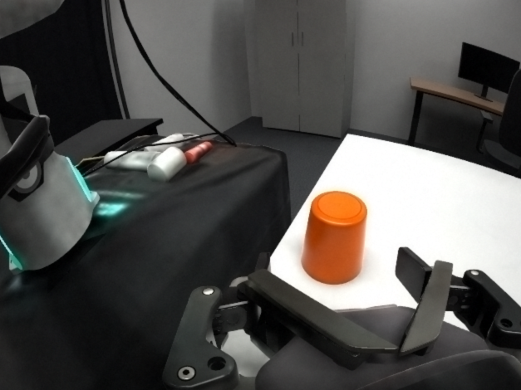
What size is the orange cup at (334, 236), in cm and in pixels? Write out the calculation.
True size: about 10.4 cm
Opposite edges: (329, 284), (339, 190)
Apparent size = sqrt((339 - 329)^2 + (284 - 190)^2) = 95 px
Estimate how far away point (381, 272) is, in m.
0.282
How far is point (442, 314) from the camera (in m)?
0.072
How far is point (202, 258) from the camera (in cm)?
26.5
